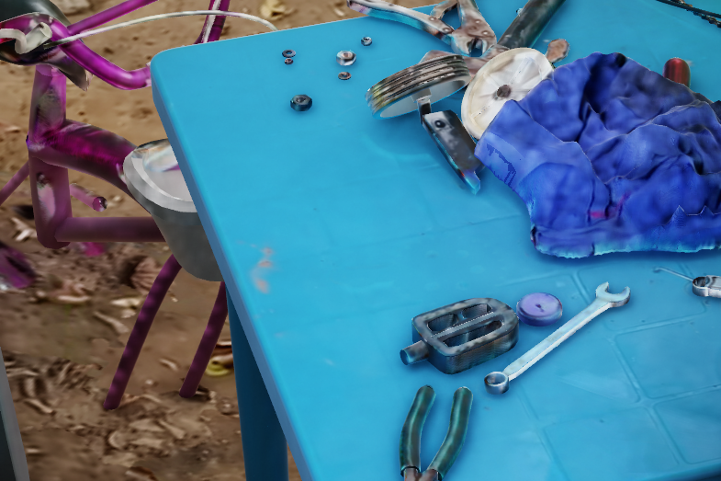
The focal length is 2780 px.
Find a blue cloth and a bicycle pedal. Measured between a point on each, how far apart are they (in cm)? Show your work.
Blue cloth: pixel (617, 192), depth: about 242.6 cm
Bicycle pedal: pixel (467, 336), depth: about 231.2 cm
Offset across the image: about 18.0 cm
Depth offset = 242.6 - 231.2 = 11.4 cm
Total distance = sqrt(offset across the image^2 + depth offset^2) = sqrt(18.0^2 + 11.4^2) = 21.3 cm
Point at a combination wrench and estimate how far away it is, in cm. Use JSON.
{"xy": [581, 318], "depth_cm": 234.2}
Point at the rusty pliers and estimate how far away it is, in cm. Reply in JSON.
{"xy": [480, 34], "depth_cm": 269.2}
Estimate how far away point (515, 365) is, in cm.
229.3
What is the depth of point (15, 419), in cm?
322.4
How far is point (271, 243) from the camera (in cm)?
244.7
